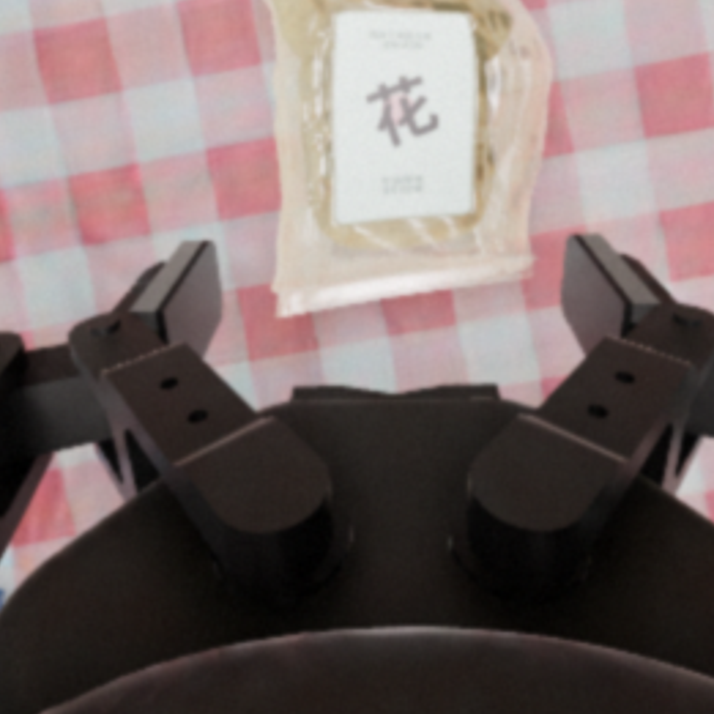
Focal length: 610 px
How far away does the point at (425, 419) sit from the point where this was shot? I need it in metres. Number only.
0.088
Does the snack packet located at (430, 143) appear closer to the camera than the point at (357, 395) in this picture?
No
Tell me the distance from the viewpoint to the point at (201, 291). I need it in metres. Number only.
0.138
Compared with the point at (376, 619), is the point at (209, 373) closer to the camera?
No
